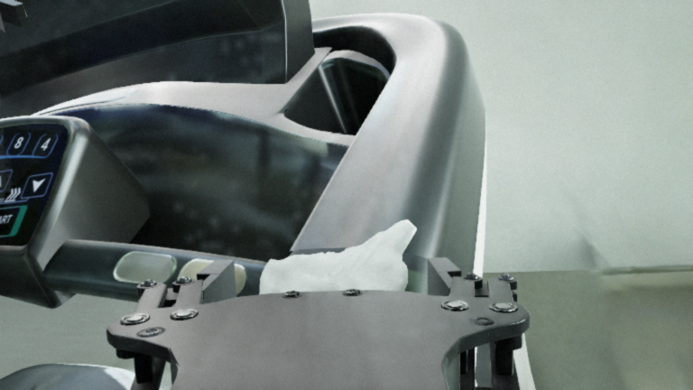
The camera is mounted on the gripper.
lateral correction for pixel [300, 64]	Left
pixel [268, 38] horizontal offset from tool tip	Left by 8 centimeters
pixel [59, 175] horizontal side vs hand	Left
Up/down to aim the gripper at pixel [300, 64] (camera frame)	Up
